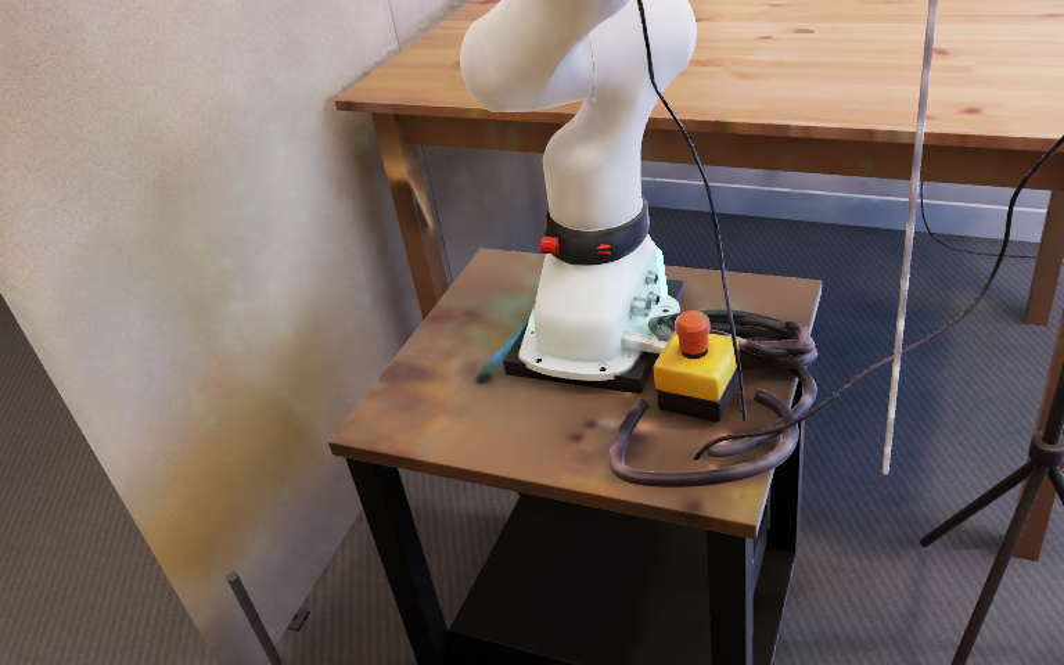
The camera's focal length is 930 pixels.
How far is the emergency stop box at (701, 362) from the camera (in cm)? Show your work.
Real span: about 9.6 cm
Edges: (677, 414), (715, 335)
Span in the image = sqrt((715 - 677)^2 + (414 - 335)^2) = 88 px
Depth = focal length * real span / span in the image = 930 * 9.6 / 88 = 101.5 cm
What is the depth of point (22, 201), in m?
1.005
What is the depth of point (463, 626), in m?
1.313
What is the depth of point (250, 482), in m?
1.424
